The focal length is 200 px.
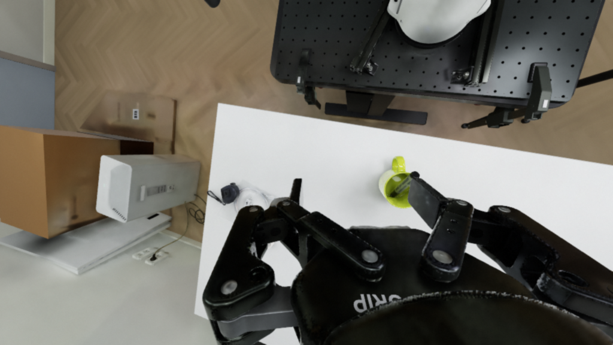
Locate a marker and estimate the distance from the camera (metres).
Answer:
[407,179], 0.434 metres

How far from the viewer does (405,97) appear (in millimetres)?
1156

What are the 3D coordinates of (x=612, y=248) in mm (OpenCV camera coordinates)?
(704, 176, 449)

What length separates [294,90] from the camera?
130.1 cm

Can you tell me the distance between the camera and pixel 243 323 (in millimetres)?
67

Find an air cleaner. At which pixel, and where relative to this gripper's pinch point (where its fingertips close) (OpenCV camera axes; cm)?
[133,182], offset (-96.7, 4.5, 87.4)

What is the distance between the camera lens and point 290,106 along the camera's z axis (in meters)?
1.319

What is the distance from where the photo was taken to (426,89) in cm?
45.5

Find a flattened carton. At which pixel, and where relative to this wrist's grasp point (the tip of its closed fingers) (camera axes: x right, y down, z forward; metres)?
[147, 113], offset (-1.313, -0.480, 1.393)

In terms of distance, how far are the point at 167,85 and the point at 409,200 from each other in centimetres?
192.8

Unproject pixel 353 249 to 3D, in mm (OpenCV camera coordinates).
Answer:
(18, 29, 75)

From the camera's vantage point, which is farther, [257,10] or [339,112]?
[257,10]

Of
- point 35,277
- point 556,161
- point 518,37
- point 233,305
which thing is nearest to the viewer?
point 233,305

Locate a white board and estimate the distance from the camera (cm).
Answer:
(140,239), 142.9 cm

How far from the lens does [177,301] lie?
109.4 centimetres

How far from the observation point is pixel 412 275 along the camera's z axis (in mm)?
71

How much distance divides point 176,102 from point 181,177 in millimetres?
615

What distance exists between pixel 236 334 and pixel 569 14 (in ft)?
2.405

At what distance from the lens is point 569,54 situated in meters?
0.393

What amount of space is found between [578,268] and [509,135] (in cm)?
143.2

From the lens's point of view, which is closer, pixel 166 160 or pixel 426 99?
pixel 426 99
